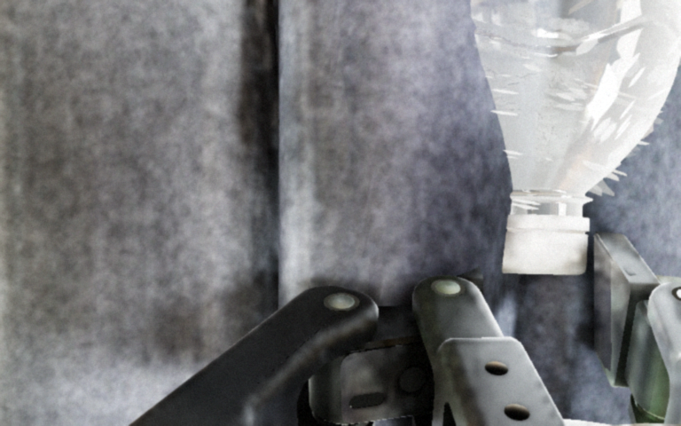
> Which is the more faraway one, the surface at (136, 214) or the surface at (598, 424)?
The surface at (136, 214).
> Is the surface at (431, 101) nearer to the point the photo was taken from than the surface at (533, 317)? Answer yes or no.
Yes.
> How far into the scene is the surface at (390, 57), counting from the camera?
132 mm.
> Compute the depth of the surface at (275, 335) in camera coordinates.
109 mm.
> Tell me the distance from the viewpoint to the surface at (503, 183).
143 mm.
> How far from the surface at (431, 101) is the surface at (598, 424)?
63 mm.
